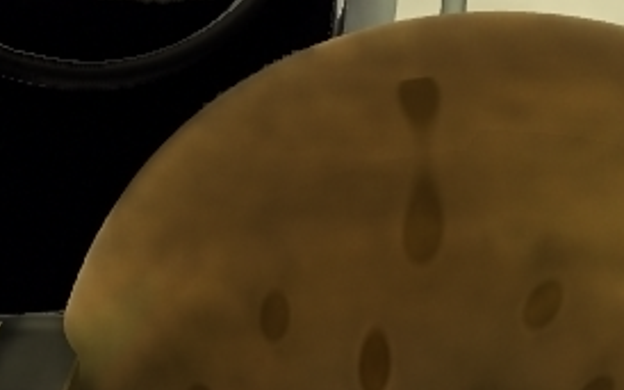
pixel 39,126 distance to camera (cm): 30.2
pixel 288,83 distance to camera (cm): 9.6
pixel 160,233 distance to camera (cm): 9.7
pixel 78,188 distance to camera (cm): 27.9
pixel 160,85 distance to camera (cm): 30.7
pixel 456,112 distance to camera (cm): 9.0
